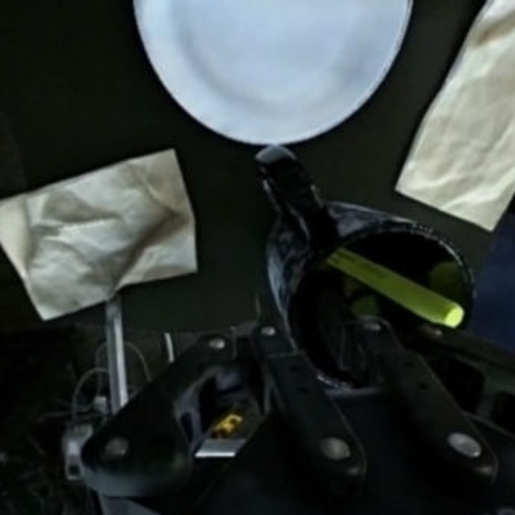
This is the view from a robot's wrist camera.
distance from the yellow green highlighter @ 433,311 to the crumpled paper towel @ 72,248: 0.268 m
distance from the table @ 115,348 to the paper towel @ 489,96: 0.360 m
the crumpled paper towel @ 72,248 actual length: 0.158 m
